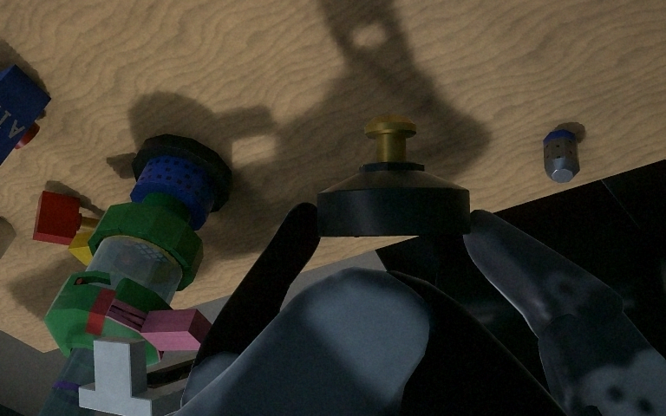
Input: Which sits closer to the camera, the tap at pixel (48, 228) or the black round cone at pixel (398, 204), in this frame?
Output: The black round cone.
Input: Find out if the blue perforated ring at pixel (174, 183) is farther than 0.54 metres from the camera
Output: No.
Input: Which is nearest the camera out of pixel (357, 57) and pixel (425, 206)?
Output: Pixel (425, 206).
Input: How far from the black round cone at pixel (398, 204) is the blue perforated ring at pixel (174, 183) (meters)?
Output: 0.26 metres.
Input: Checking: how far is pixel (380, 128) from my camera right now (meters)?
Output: 0.13 metres.
